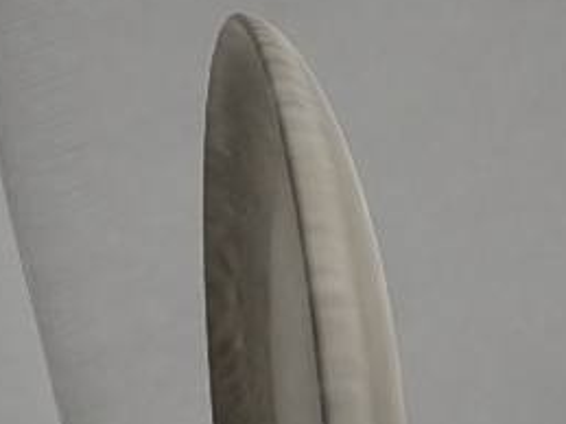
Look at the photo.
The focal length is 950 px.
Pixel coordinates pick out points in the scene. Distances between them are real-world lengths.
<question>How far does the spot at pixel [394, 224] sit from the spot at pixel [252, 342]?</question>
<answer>39.4 cm</answer>
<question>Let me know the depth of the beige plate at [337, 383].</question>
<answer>14.6 cm</answer>
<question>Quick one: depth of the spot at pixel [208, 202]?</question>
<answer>31.8 cm</answer>
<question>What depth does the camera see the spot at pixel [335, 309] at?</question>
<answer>15.0 cm</answer>
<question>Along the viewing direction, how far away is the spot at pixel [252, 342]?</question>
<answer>32.3 cm</answer>
